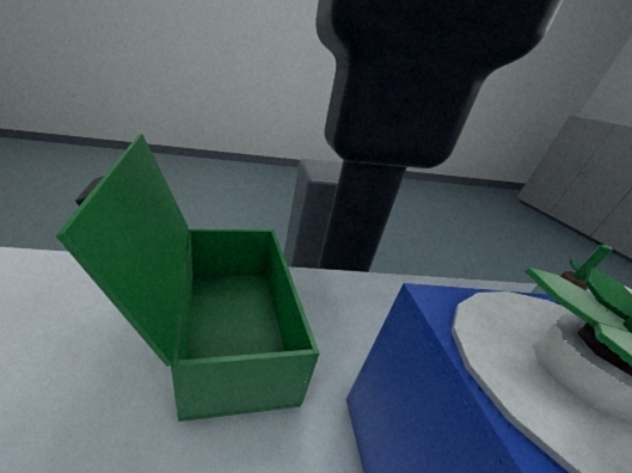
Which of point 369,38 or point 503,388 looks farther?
point 369,38

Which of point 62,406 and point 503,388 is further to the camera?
point 62,406

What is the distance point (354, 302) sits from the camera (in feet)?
1.149

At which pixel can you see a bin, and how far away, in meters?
(141,237), 0.162 meters

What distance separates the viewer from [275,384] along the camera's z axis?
0.195 meters

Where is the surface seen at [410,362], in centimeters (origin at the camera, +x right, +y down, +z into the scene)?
(4.7, 6.9, 16.2)

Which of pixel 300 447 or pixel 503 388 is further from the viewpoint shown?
pixel 300 447

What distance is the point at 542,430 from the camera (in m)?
0.111

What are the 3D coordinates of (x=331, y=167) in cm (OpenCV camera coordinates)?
(2.5, -19.3, 85.5)

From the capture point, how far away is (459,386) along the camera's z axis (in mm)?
128

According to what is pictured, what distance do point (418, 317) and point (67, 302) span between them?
1.051 ft

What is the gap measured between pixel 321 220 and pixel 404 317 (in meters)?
0.638

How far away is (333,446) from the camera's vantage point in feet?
0.678

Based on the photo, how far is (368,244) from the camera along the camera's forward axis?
640 millimetres

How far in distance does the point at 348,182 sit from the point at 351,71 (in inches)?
7.63

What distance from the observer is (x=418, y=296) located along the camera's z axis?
6.64 inches

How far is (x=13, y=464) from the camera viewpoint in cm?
13.9

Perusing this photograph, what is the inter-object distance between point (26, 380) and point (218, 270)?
19.0cm
